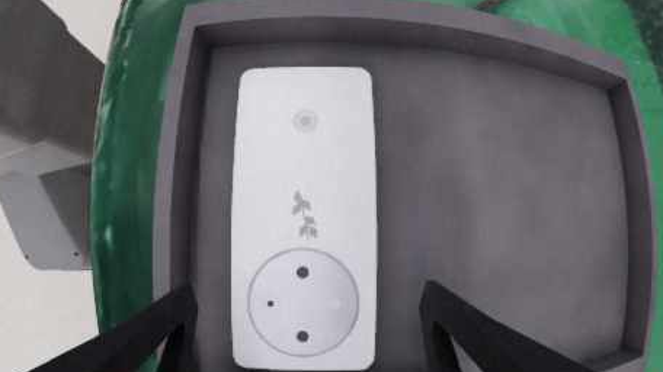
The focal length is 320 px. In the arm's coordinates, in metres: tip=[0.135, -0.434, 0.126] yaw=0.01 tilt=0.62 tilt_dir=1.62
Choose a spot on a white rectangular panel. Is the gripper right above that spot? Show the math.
White rectangular panel: at (278, 240)
Where the gripper would land: (310, 284)
Gap right in the picture ≈ -0.016 m
Gap up in the picture ≈ 0.021 m
Picture right, in the arm's axes = (cos(yaw), sin(yaw)) = (cos(0.01), sin(0.01)) = (1.000, 0.010)
Picture up, in the arm's axes = (-sin(yaw), cos(yaw)) = (-0.010, 1.000)
Move = gap right × picture right + gap up × picture up = -0.016 × (1.000, 0.010) + 0.021 × (-0.010, 1.000) = (-0.016, 0.021) m
Goal = tip + move = (0.135, -0.434) + (-0.016, 0.021) = (0.119, -0.413) m
Distance to move = √((-0.016)² + 0.021²) = 0.026 m
Lined up (within 0.02 m)? 0.026 ≥ 0.02, so no
